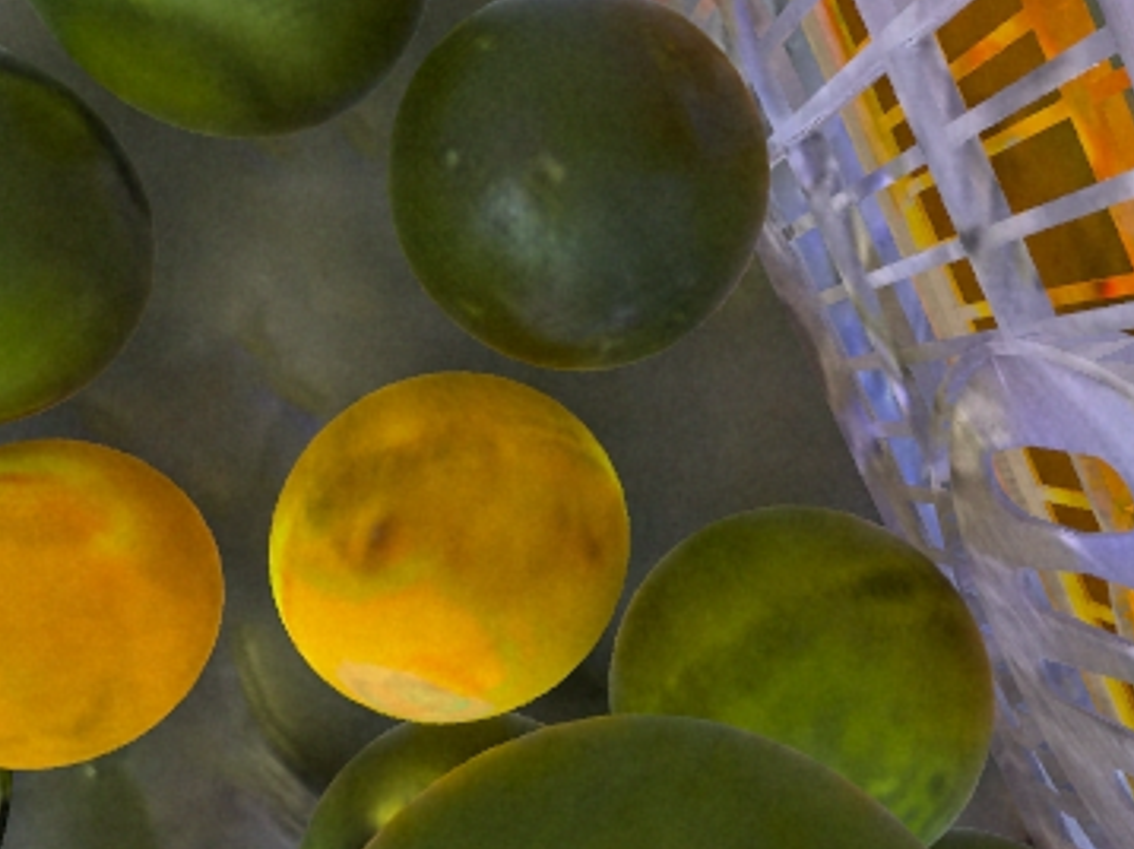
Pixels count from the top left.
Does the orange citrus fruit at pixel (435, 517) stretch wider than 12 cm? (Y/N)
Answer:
N.
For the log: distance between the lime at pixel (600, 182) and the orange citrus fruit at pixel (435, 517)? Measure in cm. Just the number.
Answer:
5.0
